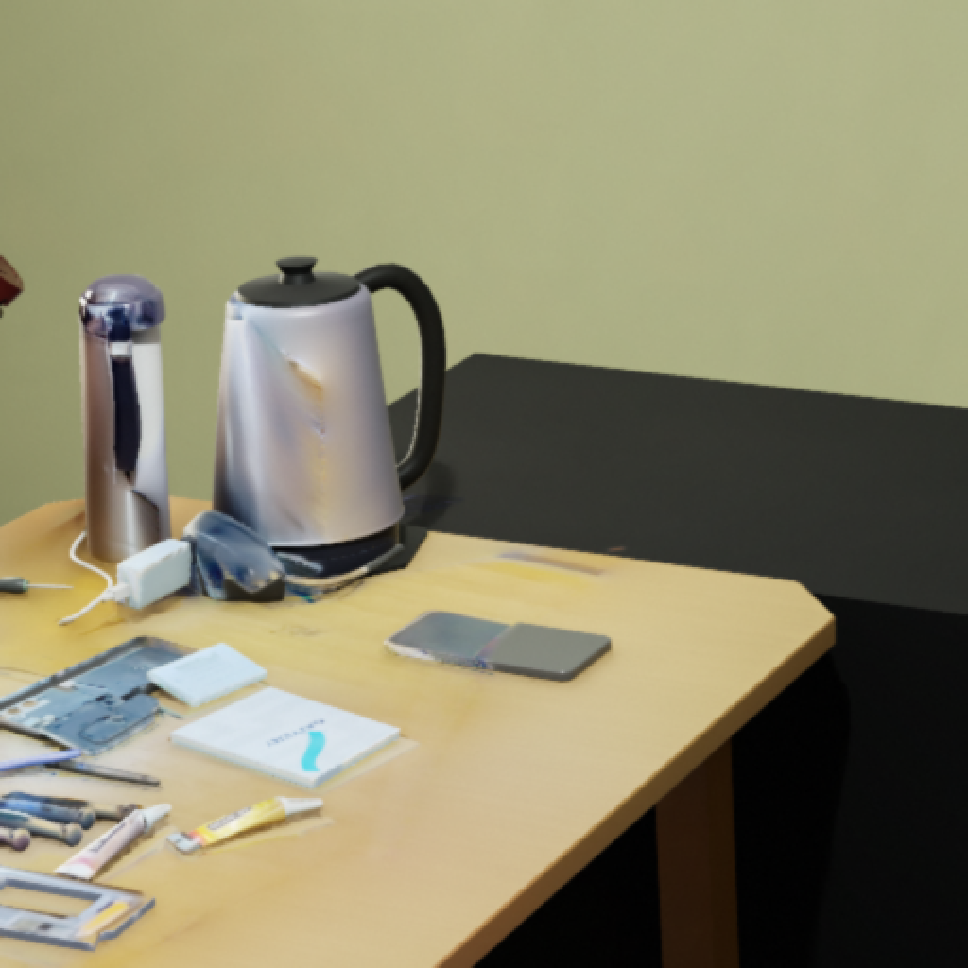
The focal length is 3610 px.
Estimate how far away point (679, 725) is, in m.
2.51
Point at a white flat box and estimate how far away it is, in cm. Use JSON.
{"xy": [282, 743], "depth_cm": 249.7}
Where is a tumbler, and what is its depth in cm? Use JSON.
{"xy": [135, 362], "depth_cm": 281.7}
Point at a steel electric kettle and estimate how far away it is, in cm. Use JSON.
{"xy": [290, 411], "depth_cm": 275.5}
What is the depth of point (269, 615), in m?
2.75
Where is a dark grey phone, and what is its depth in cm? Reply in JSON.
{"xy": [424, 639], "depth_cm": 265.8}
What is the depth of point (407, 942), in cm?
221.9
